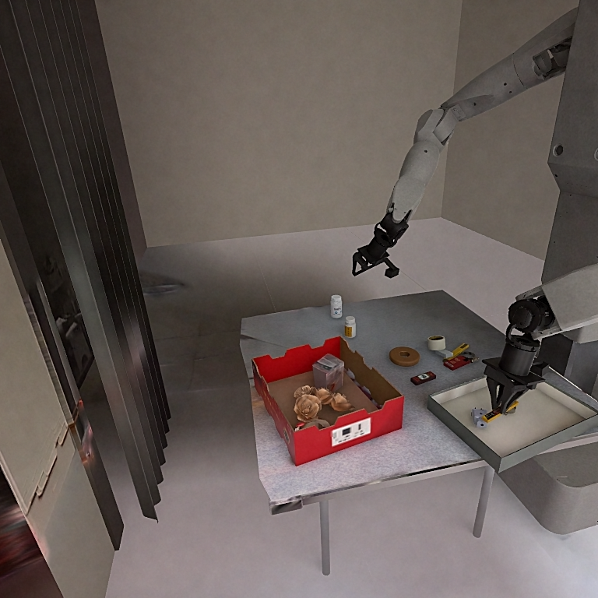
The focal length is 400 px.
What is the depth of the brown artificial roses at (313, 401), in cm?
95.5
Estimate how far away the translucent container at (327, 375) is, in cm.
105.3
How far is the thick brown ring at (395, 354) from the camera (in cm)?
111.0
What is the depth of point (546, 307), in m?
0.79
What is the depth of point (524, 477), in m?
1.24
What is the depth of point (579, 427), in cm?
85.7
